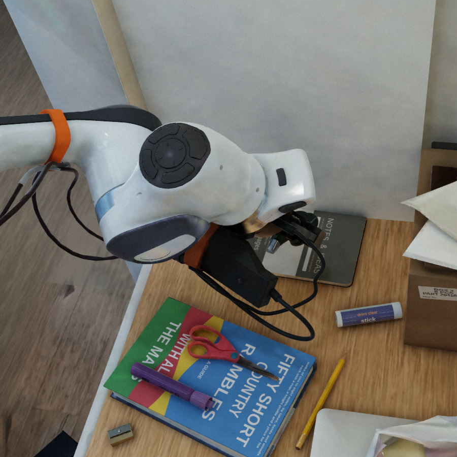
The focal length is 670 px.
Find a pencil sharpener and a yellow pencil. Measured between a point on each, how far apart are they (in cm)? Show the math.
Pencil sharpener: at (126, 430), depth ~ 87.0 cm
Yellow pencil: at (326, 389), depth ~ 87.5 cm
Gap in the image plane ~ 26.5 cm
Depth gap = 87.5 - 87.0 = 0.5 cm
Distance = sqrt(gap in the image plane**2 + depth gap**2) = sqrt(26.5**2 + 0.5**2) = 26.5 cm
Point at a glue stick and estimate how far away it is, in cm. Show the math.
Position in the image: (369, 311)
Opposite edges: (335, 319), (393, 310)
Size in pixels = sqrt((393 - 335)**2 + (319 - 310)**2) = 59 px
True size ~ 8.0 cm
Depth = focal length * true size / size in pixels = 670 * 8.0 / 59 = 90.8 cm
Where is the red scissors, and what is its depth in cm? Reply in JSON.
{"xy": [220, 351], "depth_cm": 88.9}
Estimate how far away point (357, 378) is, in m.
0.887
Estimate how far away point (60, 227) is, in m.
2.111
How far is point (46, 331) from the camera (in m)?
1.872
